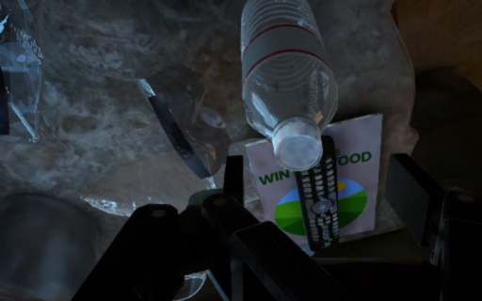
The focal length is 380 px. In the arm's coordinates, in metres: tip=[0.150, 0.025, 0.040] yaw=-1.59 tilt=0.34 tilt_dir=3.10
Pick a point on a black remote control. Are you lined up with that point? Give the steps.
Black remote control: at (316, 204)
Going straight down, the gripper lands at: (295, 84)
Error right in the picture: about 0.057 m
Error up in the picture: about -0.242 m
Picture right, in the arm's axes = (cos(yaw), sin(yaw)) = (cos(-1.59), sin(-1.59)) = (-0.019, -1.000)
Picture up, in the arm's axes = (-sin(yaw), cos(yaw)) = (1.000, -0.019)
Move = error right * picture right + error up * picture up = 0.057 * (-0.019, -1.000) + (-0.242) * (1.000, -0.019) = (-0.243, -0.052) m
Goal = tip + move = (0.150, 0.025) + (-0.243, -0.052) = (-0.093, -0.027) m
Length of the move = sqrt((-0.243)^2 + (-0.052)^2) = 0.249 m
Lined up (within 0.02 m)? 0.249 >= 0.02, so no
